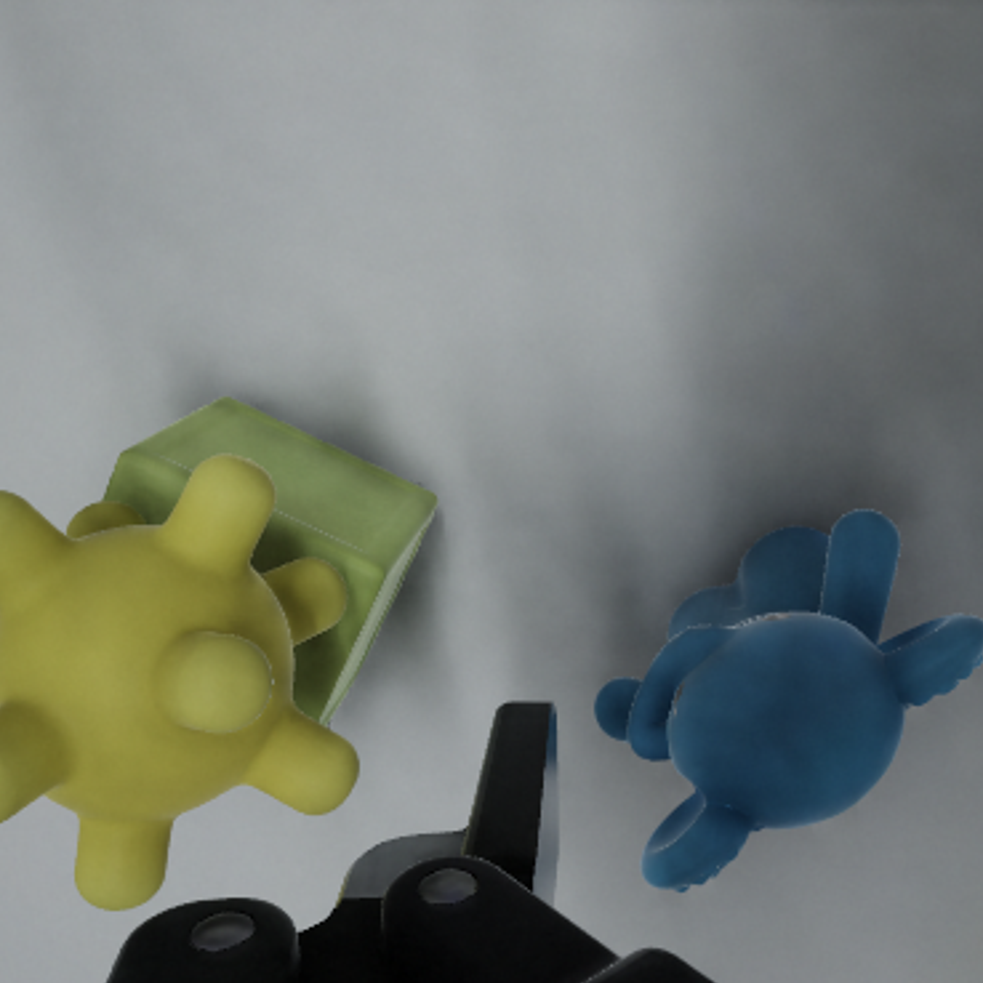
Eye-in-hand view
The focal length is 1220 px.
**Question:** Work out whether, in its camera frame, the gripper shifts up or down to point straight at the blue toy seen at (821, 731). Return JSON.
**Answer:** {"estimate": "down"}

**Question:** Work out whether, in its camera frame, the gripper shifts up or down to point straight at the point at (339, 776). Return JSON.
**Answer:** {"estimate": "down"}

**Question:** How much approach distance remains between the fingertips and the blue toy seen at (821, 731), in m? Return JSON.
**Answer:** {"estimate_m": 0.034}

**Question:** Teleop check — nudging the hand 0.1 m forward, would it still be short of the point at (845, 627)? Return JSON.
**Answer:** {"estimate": false}

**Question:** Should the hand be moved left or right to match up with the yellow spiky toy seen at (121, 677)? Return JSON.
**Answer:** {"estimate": "left"}

